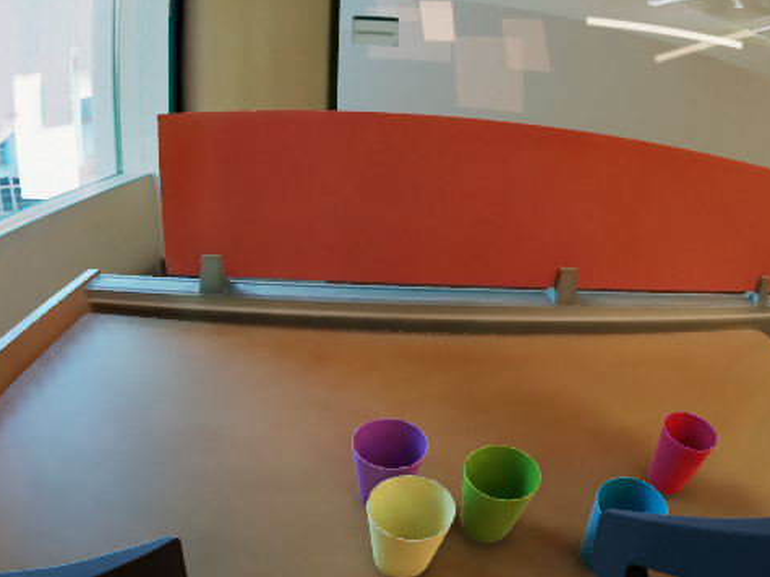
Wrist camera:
[request] How far sideways must you move the gripper to be aligned with the pale yellow plastic cup seen at x=425, y=521? A rough figure will do. Tell me briefly.
[reply] Probably 7 cm to the right.
[request] Depth reading at the pale yellow plastic cup seen at x=425, y=521? A rough figure will do. Tell me briefly.
[reply] Depth: 40 cm.
[request] Quick one: lateral offset from the jaws to the green plastic cup seen at x=508, y=469? A rough figure will do. Answer in a sentence.
[reply] It comes to 16 cm to the right.
